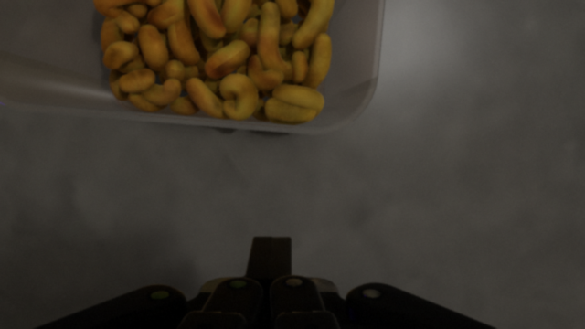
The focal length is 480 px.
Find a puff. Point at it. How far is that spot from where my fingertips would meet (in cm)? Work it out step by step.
Where the fingertips would meet: pixel (274, 264), depth ≈ 16.4 cm
Puff: pixel (243, 102), depth ≈ 29.2 cm
Ahead = object depth - fingertip depth = 29.2 - 16.4 = 12.8 cm
Right of the fingertips ≈ -2.4 cm
Down from the fingertips ≈ -7.2 cm
Distance = √(ahead² + right² + down²) = √(12.8² + (-2.4)² + (-7.2)²) = 14.9 cm
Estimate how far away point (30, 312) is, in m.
0.338
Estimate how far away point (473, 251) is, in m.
0.349
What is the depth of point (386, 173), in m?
0.343
